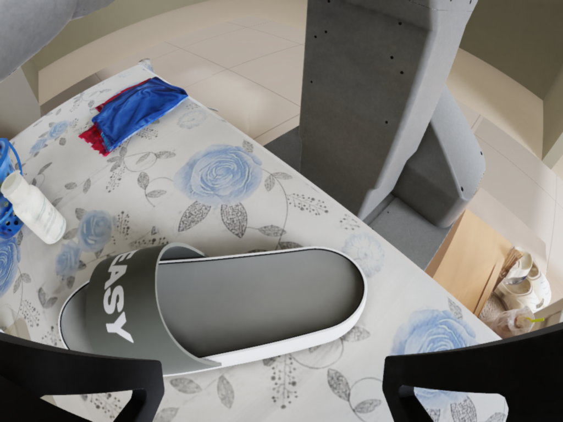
Tell me if the white bottle located at 43,224 is beyond 10 cm from the camera. (Y/N)
Y
Depth reading at the blue cloth located at 131,102?
around 40.3 cm
What distance is there between point 441,1 and the white bottle located at 43,224?
around 48.8 cm
From the camera, how far is point 441,1?
around 17.8 cm
Check whether the distance from the camera to point 214,335 is below 10 cm. (Y/N)
N
Which is the closer of the two, point 390,134 or point 108,315?
point 108,315
Looking at this photo, what's the depth of point 286,258?
around 24.0 cm
Of point 472,7 and point 409,165, which one is farther from the camera?
point 409,165
